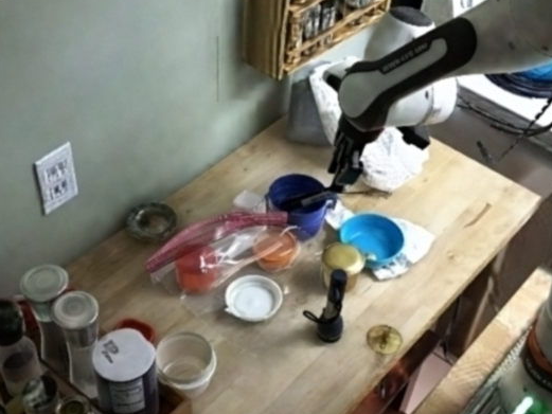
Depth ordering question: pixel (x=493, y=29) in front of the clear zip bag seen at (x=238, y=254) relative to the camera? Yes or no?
Yes.
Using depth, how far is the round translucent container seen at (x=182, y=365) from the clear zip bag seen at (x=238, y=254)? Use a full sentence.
In the real scene, the round translucent container seen at (x=182, y=365) and the clear zip bag seen at (x=238, y=254) are separated by 0.22 m, point to point.
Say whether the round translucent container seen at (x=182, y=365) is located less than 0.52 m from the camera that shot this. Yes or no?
No.
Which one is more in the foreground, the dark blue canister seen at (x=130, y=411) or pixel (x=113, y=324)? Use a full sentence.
Of the two, the dark blue canister seen at (x=130, y=411) and pixel (x=113, y=324), the one nearest the camera is the dark blue canister seen at (x=130, y=411).
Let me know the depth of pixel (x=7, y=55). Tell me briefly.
The range from the camera to pixel (x=7, y=55) is 1.09 m.
